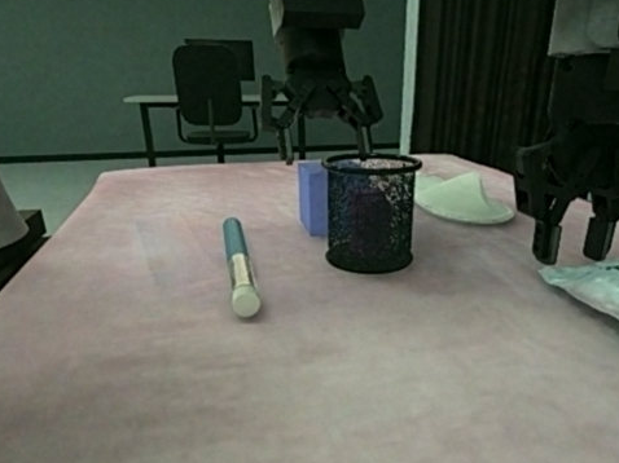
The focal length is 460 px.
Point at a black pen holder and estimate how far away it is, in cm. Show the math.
Pixel: (394, 264)
Opposite edges: (327, 213), (413, 213)
Span in the image = 413 - 327 = 86 px
Real span: about 7.7 cm
Distance = focal length * real span / span in the image = 460 * 7.7 / 86 = 41.2 cm
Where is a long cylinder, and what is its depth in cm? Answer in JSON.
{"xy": [241, 259], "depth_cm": 38.8}
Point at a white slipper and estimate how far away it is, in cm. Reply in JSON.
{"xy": [442, 198], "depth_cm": 60.1}
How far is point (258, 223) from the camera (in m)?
0.55
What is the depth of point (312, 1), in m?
0.49
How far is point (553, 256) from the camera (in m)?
0.40
